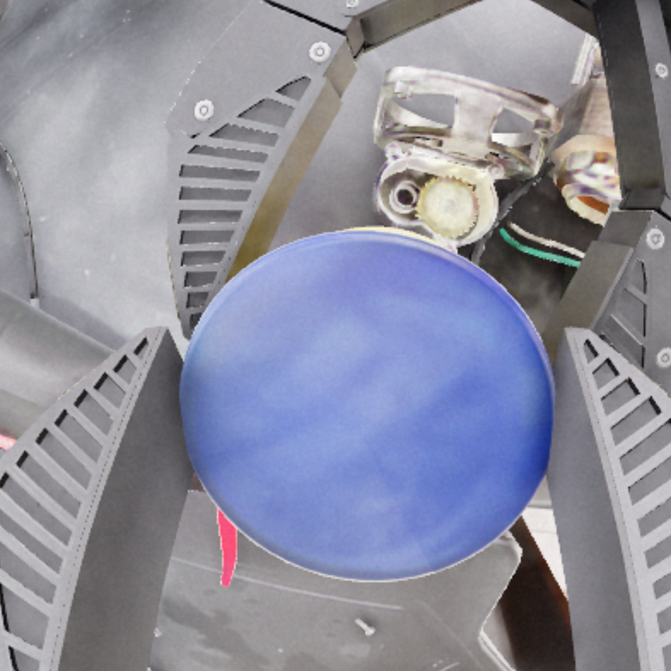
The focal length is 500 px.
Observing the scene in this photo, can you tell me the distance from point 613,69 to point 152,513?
140 mm

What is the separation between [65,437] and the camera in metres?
0.07

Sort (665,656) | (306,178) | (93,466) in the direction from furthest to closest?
(306,178) → (93,466) → (665,656)

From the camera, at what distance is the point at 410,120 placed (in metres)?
0.23

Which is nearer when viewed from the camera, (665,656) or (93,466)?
(665,656)

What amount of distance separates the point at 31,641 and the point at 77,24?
1.091ft

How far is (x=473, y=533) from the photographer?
0.290 feet

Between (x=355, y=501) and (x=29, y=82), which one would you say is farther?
(x=29, y=82)

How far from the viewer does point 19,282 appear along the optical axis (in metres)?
0.26

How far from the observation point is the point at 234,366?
0.281 ft

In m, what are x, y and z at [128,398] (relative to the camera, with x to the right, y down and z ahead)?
(-0.033, 0.010, 0.074)

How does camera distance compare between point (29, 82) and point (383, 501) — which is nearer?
point (383, 501)

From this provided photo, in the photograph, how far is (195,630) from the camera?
25.9 cm

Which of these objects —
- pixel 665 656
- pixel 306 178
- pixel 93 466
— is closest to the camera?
pixel 665 656

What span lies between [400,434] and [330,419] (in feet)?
0.04

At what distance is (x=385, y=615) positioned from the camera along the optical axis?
0.834 ft

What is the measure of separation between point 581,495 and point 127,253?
249mm

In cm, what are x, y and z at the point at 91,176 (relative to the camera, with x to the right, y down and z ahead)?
(-14.1, -8.5, 25.3)

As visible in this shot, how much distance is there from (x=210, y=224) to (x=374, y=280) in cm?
4.4

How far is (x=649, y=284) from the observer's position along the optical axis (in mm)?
93

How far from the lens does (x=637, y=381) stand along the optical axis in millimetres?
66

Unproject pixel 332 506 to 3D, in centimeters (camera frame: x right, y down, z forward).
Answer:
(-0.1, 3.2, 9.0)

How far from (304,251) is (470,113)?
12.2 cm
